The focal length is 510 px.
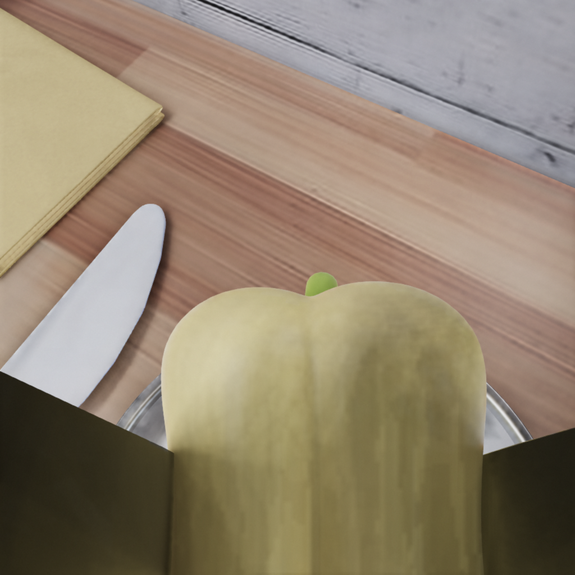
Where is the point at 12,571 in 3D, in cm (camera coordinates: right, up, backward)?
(-1.5, -1.6, -2.9)

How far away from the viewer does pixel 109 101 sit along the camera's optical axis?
7.44 inches

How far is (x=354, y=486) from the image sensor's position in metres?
0.054

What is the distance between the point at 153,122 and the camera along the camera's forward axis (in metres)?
0.187

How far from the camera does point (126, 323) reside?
15.0 cm

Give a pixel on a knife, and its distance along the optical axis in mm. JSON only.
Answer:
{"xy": [131, 257], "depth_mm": 160}

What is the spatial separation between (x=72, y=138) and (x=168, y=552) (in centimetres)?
16.2

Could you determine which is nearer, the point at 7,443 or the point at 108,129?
the point at 7,443

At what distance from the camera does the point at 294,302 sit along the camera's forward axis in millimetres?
64

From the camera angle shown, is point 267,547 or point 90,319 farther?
point 90,319

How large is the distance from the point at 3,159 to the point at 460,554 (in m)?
0.189

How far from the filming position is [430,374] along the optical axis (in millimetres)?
57

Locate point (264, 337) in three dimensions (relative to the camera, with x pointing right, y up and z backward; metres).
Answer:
(-0.003, -0.006, -0.059)

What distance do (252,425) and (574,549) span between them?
0.106ft

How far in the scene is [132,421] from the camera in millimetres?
113

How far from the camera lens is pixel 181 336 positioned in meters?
0.064

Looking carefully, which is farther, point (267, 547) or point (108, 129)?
point (108, 129)

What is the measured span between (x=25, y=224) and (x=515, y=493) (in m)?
0.165
